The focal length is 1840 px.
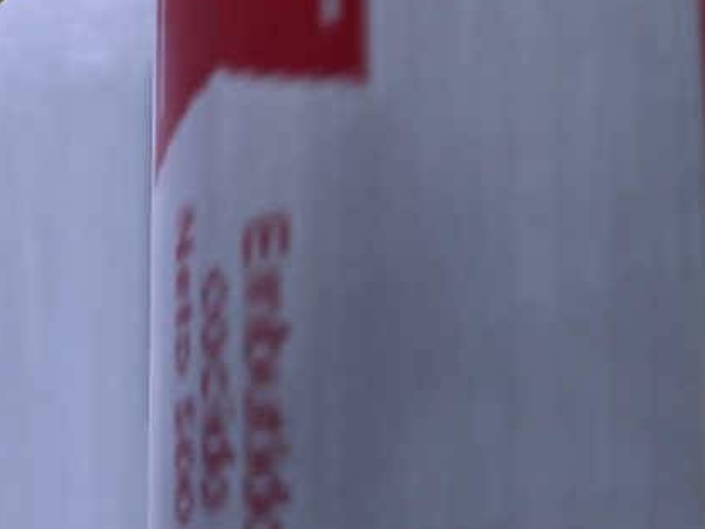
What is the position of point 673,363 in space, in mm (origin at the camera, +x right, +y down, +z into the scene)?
(15, 5, 88)

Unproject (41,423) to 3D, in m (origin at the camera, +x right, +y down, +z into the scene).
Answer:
(-0.028, 0.014, 0.166)

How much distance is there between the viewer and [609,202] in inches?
3.55

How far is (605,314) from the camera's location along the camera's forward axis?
89mm

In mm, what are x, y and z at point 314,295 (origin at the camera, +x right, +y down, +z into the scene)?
(-2, 2, 98)

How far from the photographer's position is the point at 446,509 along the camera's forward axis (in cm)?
9.1

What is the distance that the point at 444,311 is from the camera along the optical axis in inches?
3.65

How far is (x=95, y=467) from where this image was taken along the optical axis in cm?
16.3

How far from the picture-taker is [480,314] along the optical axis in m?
0.092

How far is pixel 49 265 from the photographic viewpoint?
0.552ft

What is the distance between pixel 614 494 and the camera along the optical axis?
0.288ft

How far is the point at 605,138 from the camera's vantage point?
0.091 m
